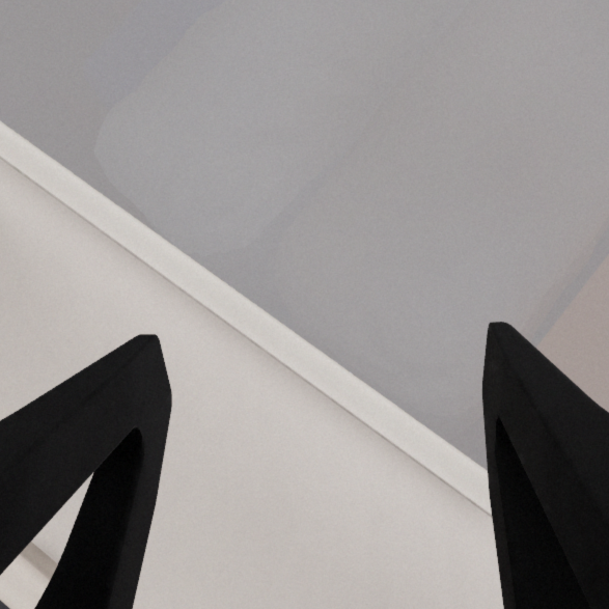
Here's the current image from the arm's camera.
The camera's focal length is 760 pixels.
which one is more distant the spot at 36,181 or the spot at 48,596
the spot at 36,181
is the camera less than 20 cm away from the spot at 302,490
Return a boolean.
false
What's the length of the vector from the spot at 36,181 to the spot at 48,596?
20.6 cm
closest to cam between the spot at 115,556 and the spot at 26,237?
the spot at 115,556
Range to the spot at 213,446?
25.6 cm
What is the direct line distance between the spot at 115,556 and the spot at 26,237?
20.6 cm
